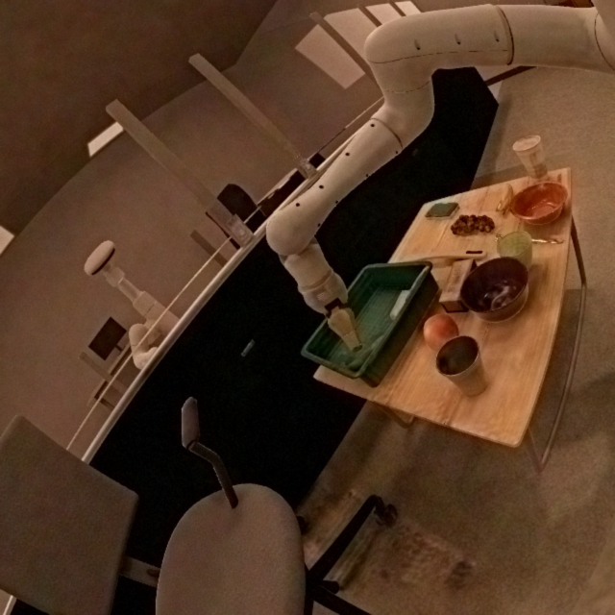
Depth of the dish brush at (420,258) from the viewer?
around 32.1 inches

distance from camera to the dark purple bowl at (496,291)?
around 22.2 inches

What's the range from the camera to pixel (276,504)?
around 19.7 inches

Camera-to-grey metal cup at (465,360) range?
around 19.1 inches

Find the depth of the office chair at (81,569).
around 14.5 inches

Find the real distance, not the image one, between the office chair at (81,569) and pixel (356,143).
around 41.7 inches

